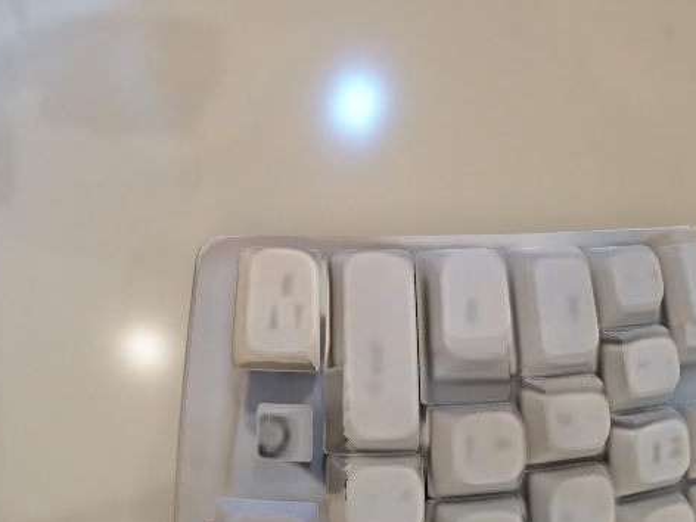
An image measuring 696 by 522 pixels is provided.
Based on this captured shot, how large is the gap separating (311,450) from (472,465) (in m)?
0.030

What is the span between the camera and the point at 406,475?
0.307 feet

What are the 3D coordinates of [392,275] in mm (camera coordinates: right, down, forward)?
(9, 3, 108)

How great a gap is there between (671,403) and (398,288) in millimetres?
69

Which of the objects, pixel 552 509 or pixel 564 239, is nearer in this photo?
pixel 552 509

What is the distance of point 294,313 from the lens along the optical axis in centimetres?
10.4

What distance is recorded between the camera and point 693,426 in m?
0.102

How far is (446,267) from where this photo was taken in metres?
0.109

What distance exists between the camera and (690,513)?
0.296 ft

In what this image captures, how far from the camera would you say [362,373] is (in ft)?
0.330

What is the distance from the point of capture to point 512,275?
11.3 centimetres

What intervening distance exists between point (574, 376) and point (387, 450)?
0.039 metres

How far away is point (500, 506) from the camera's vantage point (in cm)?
9.3

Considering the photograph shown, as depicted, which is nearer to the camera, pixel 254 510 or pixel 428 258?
pixel 254 510

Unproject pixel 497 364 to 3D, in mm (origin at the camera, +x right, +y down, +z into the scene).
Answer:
(30, 21, 108)

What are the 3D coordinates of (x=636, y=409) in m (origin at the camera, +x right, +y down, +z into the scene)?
(0.062, 0.034, 0.108)

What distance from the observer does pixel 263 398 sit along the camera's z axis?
4.27 inches

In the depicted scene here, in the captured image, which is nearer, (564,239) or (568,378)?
(568,378)

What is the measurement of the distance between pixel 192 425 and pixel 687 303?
0.110 meters

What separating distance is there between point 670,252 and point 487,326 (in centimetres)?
5.1

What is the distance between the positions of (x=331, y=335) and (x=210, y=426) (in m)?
0.031
